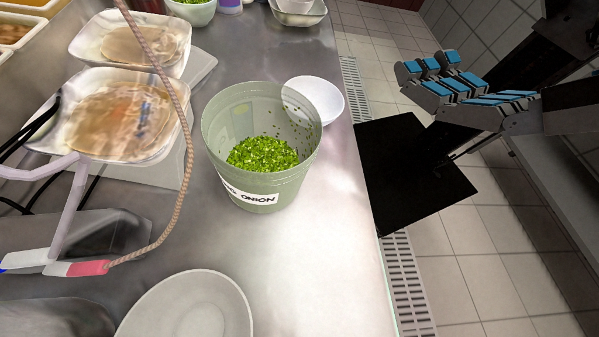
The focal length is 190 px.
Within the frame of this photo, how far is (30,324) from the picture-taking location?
0.399ft

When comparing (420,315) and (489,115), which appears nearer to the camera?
(489,115)

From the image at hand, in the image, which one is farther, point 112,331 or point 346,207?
point 346,207

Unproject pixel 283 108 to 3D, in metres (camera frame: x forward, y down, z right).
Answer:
(0.237, -0.073, -0.020)

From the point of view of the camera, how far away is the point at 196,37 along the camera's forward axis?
0.43 meters

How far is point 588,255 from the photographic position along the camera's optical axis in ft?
3.11

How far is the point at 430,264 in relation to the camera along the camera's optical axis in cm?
107.5

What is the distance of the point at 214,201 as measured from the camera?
0.26 m

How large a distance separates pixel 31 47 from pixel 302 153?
37.7 cm

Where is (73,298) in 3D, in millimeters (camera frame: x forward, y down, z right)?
(173, 116, -201)

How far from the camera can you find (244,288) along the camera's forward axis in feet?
0.73

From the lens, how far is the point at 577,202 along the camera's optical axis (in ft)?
3.58

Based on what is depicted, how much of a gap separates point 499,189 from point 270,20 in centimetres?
187.1

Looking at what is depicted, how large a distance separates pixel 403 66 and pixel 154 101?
33.4cm

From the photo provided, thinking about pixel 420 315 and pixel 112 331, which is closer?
pixel 112 331

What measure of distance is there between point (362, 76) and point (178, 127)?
1.91 meters

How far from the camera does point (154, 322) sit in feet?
0.59

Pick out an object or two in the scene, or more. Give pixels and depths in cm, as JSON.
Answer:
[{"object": "round plastic tub", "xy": [265, 171], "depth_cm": 25.7}]
